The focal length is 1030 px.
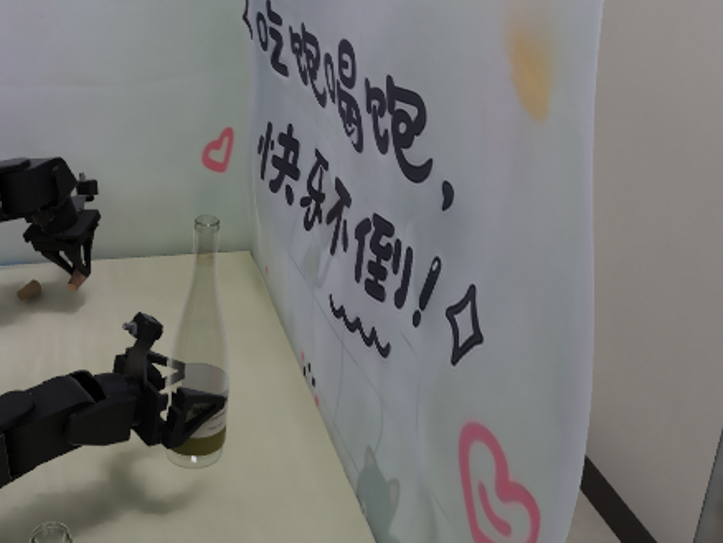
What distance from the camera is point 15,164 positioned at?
4.519 ft

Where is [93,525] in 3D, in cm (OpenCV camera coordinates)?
(-30.4, 28.3, 118.6)

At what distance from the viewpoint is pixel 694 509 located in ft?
6.938

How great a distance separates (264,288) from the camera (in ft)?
5.528

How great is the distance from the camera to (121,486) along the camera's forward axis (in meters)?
1.247

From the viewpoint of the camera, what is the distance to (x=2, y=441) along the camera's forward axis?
41.29 inches

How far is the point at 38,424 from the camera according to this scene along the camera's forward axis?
107.6cm

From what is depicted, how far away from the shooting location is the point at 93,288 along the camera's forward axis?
1635 millimetres

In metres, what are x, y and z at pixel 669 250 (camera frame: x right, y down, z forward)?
(0.601, -0.049, 2.086)

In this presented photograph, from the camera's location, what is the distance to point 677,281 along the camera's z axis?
2074 millimetres

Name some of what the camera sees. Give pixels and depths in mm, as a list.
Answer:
- clear glass wine bottle [198,352]: 1184 mm
